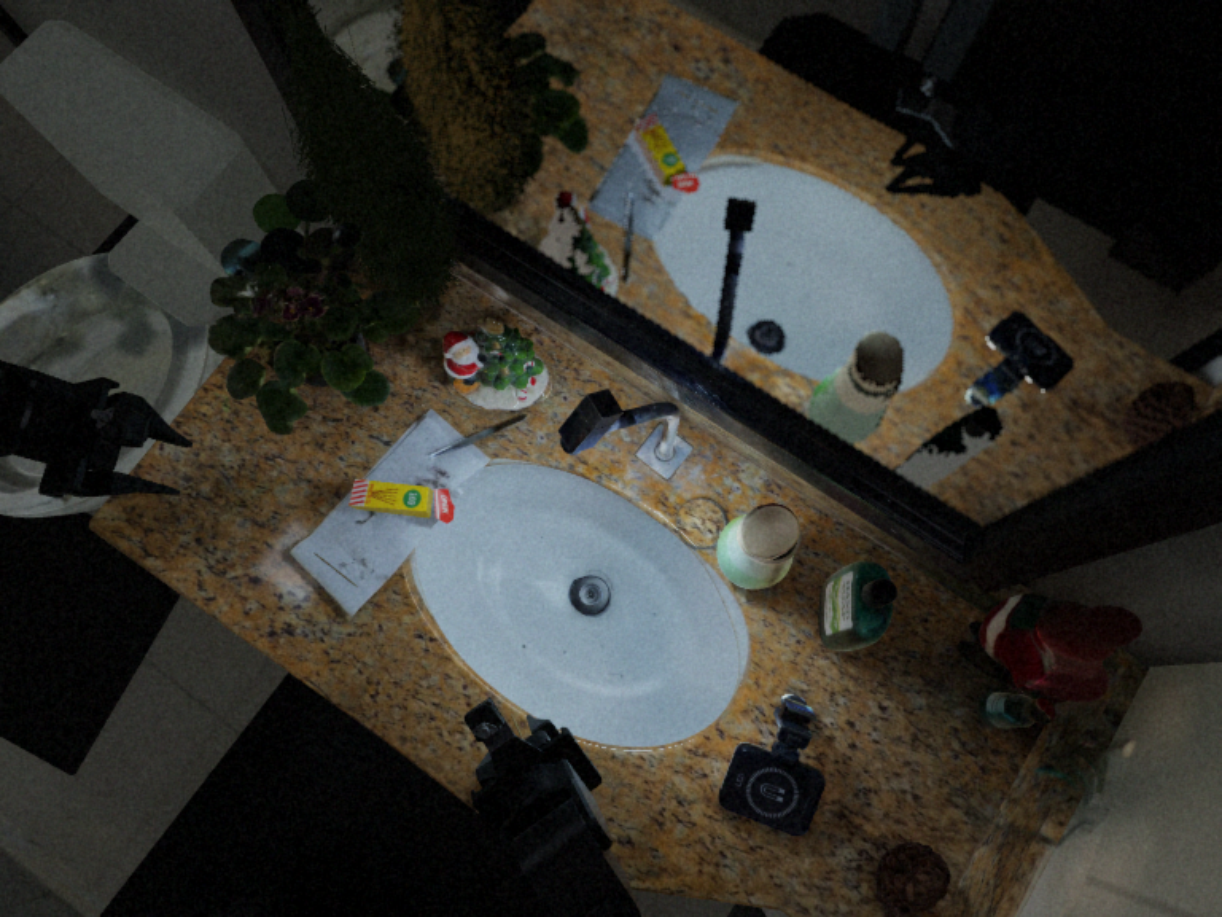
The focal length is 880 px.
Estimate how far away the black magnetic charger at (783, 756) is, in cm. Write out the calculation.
Physical size: about 12.5 cm
Edge pixels: (759, 822), (805, 702)
Size in pixels = sqrt((805 - 759)^2 + (822 - 702)^2) = 129 px
Depth = focal length * physical size / size in pixels = 880 * 12.5 / 129 = 85.3 cm
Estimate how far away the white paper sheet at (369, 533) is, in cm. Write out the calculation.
Physical size: about 9.9 cm
Edge pixels: (338, 503), (400, 564)
Size in pixels = sqrt((400 - 338)^2 + (564 - 503)^2) = 87 px
Depth = focal length * physical size / size in pixels = 880 * 9.9 / 87 = 100.1 cm
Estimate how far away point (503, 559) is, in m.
1.079
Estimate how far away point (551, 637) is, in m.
1.065
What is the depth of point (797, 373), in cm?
72.5
